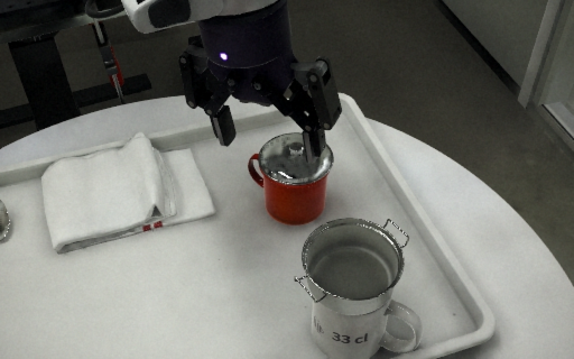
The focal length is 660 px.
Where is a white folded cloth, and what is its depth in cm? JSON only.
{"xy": [155, 185], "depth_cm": 85.4}
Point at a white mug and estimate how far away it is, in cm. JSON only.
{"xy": [353, 337], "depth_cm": 67.7}
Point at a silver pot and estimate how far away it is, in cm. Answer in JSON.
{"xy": [342, 277], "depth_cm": 67.7}
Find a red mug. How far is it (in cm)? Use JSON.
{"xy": [289, 209], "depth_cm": 82.8}
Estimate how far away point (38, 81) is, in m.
1.07
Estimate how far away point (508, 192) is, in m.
1.91
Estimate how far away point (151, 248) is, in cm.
82.7
